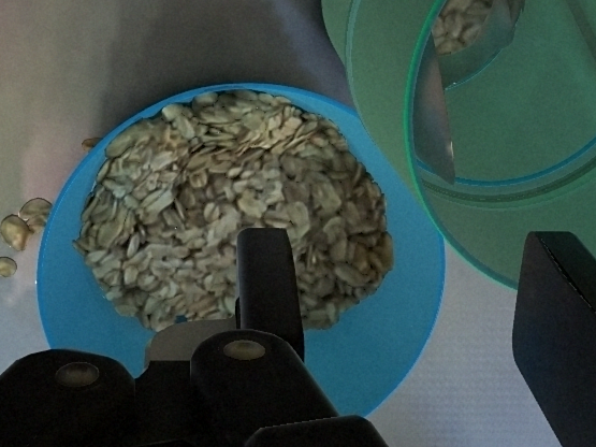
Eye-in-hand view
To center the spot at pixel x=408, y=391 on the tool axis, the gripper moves 0.043 meters right and 0.130 meters down.
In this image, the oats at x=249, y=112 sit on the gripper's left.
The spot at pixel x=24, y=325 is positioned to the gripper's left.
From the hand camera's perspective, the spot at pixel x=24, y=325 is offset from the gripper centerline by 0.096 meters down.
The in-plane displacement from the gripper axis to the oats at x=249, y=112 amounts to 0.015 meters left and 0.020 meters down.
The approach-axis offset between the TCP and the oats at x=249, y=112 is 0.165 meters.
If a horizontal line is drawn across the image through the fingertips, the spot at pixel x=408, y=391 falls below it.
